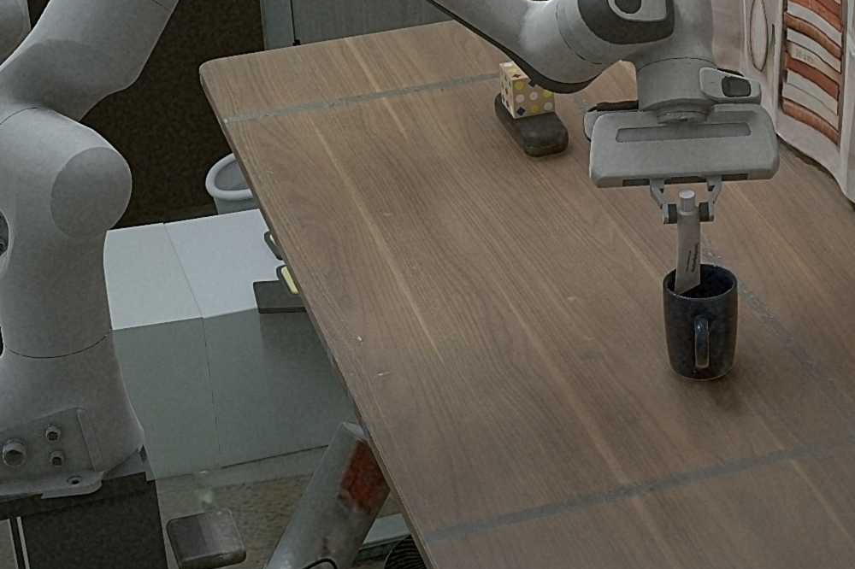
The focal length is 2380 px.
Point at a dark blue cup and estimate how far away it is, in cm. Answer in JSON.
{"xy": [691, 349], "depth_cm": 255.3}
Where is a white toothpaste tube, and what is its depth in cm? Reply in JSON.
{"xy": [687, 282], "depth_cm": 255.6}
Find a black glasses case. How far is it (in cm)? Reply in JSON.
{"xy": [555, 134], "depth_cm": 307.2}
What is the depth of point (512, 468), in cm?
244.3
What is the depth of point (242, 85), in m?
3.337
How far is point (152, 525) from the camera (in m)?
2.483
